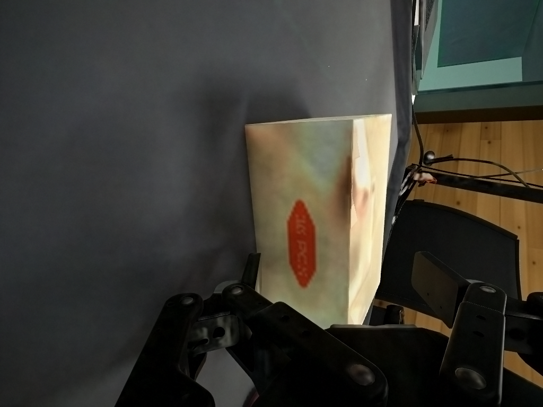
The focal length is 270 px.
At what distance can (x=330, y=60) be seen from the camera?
233 mm

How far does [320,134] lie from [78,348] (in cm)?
12.2

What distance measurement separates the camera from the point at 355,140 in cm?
12.0

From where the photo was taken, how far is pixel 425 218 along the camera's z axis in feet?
3.445

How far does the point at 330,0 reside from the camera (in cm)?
22.0

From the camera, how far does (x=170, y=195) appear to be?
11.1 cm

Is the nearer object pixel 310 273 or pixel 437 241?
pixel 310 273

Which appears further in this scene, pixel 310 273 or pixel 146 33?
pixel 310 273

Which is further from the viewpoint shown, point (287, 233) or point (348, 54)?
point (348, 54)

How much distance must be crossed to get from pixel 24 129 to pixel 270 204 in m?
0.106

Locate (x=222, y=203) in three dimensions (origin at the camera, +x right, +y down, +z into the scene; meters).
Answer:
(-0.025, 0.000, 0.138)

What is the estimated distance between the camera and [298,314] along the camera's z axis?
0.087 meters

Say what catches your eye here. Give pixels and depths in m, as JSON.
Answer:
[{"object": "cable", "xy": [509, 170], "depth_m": 0.502}]

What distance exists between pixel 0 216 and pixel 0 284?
18 millimetres

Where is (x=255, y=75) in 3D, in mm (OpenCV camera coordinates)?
(-9, -71, 149)

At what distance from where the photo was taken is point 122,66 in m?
0.090

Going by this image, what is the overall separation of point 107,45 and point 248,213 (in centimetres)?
10.0

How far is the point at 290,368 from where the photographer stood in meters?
0.075
